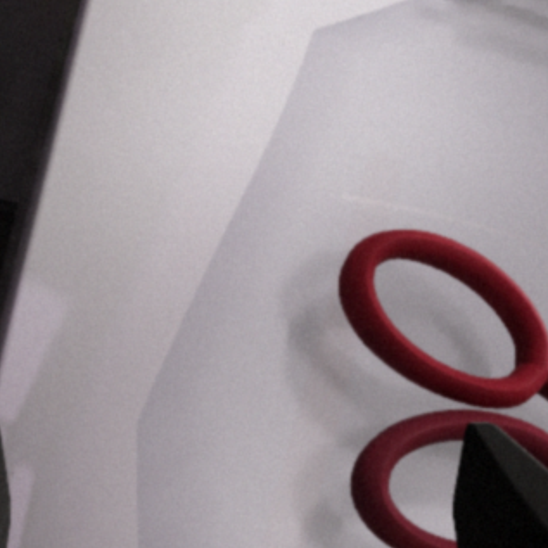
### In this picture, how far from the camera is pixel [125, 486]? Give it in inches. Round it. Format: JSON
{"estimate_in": 10}

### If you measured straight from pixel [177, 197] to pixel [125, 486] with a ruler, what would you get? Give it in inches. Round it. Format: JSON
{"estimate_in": 3}

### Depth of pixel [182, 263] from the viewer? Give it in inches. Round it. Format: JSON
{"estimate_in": 11}

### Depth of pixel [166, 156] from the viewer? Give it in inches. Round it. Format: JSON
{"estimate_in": 12}

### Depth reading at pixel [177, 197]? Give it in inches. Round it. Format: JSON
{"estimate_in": 12}

